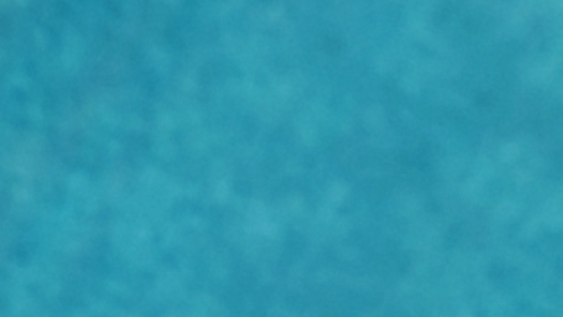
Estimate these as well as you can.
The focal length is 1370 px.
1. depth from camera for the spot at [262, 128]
390 millimeters.
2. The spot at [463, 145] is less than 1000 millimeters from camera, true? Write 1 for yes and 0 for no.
1
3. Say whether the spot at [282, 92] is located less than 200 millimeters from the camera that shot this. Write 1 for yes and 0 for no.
0
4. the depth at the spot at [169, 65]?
380 millimeters.
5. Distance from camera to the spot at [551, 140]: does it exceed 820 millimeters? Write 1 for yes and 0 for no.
0
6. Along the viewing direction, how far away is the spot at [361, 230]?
407 millimeters.
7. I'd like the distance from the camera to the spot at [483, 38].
381 millimeters.
